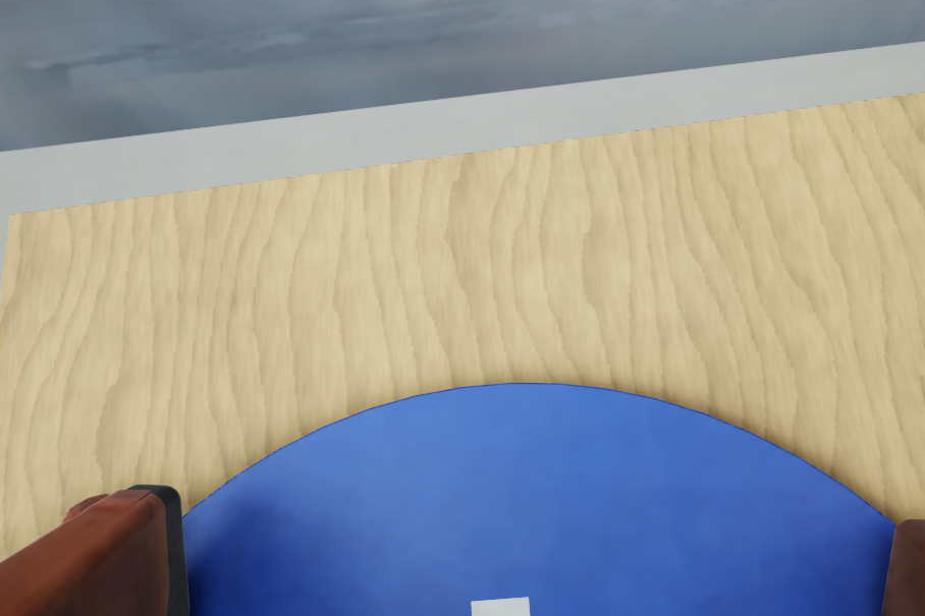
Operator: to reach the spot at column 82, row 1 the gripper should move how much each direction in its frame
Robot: left: 18 cm; up: 7 cm; forward: 25 cm
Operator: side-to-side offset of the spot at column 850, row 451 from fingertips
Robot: right: 5 cm
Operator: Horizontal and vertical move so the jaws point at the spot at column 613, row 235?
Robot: right: 1 cm; up: 4 cm
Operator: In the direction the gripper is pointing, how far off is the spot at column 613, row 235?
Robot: 4 cm
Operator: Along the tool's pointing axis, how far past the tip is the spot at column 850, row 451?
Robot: 2 cm
